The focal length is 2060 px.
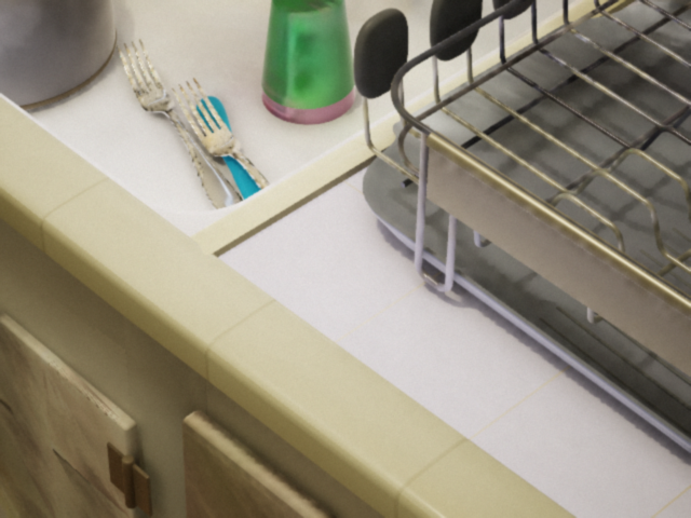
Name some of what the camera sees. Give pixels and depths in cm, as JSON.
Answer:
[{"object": "fork", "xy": [213, 182], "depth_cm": 159.5}, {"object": "cup", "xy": [317, 113], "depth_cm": 165.2}, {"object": "dish rack", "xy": [579, 226], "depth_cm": 112.1}]

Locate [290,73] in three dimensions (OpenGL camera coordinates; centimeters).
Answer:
(-4.3, 14.6, -163.0)

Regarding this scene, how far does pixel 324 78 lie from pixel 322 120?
40 mm

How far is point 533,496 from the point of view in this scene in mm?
1132

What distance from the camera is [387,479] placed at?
1.145 metres

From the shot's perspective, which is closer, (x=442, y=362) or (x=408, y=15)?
(x=442, y=362)

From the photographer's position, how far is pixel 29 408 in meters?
1.482

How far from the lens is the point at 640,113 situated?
130.4 centimetres

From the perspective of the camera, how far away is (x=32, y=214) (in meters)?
1.307

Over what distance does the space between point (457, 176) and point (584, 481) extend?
0.187 meters

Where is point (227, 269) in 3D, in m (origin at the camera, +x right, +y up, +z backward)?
(-0.072, -0.006, -1.264)

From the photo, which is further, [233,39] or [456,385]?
[233,39]

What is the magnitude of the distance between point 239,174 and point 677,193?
41.4 centimetres

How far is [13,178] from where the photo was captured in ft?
4.350

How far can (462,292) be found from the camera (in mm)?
1262

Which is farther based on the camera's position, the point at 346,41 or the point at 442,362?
the point at 346,41

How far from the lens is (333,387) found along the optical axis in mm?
1191

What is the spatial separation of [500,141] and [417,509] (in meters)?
0.305
